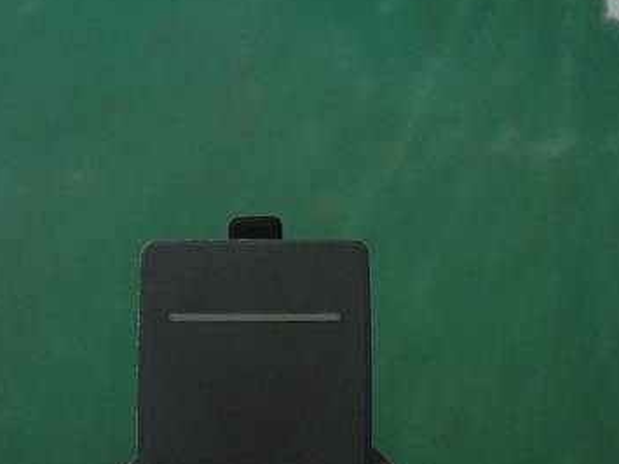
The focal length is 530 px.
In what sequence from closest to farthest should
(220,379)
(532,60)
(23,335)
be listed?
(220,379) → (23,335) → (532,60)

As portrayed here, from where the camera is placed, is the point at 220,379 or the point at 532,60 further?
the point at 532,60

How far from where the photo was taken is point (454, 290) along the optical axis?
0.582 ft

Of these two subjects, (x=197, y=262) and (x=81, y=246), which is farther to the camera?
(x=81, y=246)

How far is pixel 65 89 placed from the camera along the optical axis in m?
0.183

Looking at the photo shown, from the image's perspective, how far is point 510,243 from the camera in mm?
184

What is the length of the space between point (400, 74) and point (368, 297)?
127mm

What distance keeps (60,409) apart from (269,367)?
0.105m

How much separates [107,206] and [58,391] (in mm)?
66

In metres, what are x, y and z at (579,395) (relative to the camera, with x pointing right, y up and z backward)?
(0.102, -0.057, -0.173)

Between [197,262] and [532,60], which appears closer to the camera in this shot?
[197,262]

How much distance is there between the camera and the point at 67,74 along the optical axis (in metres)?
0.184

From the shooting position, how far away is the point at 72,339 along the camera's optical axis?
16.0cm

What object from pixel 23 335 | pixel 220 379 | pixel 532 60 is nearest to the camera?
pixel 220 379

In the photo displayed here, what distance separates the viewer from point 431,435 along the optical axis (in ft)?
0.540

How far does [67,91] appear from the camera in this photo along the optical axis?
18.3 centimetres

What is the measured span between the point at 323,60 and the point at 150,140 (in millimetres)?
71

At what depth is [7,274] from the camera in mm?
163

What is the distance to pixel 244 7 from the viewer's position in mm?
198

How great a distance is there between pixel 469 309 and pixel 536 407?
4.4cm

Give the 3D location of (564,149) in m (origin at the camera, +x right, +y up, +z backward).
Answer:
(0.104, 0.035, -0.197)

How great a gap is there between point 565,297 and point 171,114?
0.524ft

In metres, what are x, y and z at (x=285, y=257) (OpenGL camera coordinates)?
(-0.004, -0.005, -0.095)
